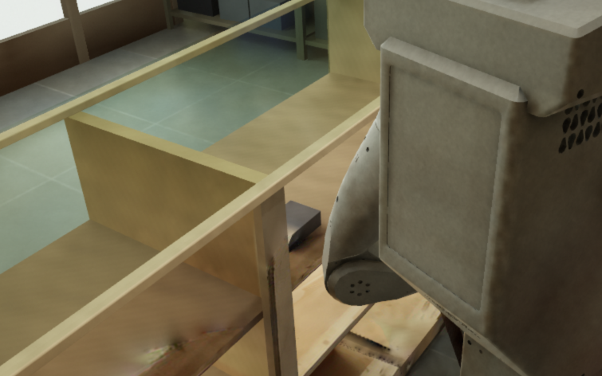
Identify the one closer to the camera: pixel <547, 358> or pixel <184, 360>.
Pixel <547, 358>.
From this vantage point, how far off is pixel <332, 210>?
113.9 centimeters.
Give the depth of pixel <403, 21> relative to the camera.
68.3 centimeters.
